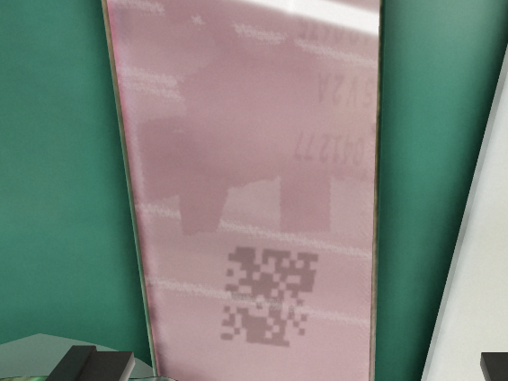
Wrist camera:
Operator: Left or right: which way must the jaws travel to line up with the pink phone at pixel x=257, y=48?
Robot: left
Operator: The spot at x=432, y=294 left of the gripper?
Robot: no
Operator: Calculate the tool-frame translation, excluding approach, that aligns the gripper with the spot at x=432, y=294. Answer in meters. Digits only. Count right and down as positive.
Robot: (0.035, 0.014)
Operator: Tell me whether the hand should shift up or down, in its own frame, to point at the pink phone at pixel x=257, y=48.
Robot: up
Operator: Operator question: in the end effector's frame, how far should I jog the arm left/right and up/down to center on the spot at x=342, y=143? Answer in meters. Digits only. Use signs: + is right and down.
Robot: (0.007, -0.035)
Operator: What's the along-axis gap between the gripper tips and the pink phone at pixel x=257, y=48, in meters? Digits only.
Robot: 0.051
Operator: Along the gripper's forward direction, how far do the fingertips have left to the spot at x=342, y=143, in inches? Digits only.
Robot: 2.0
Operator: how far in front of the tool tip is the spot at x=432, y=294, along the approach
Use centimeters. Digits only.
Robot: 6.1
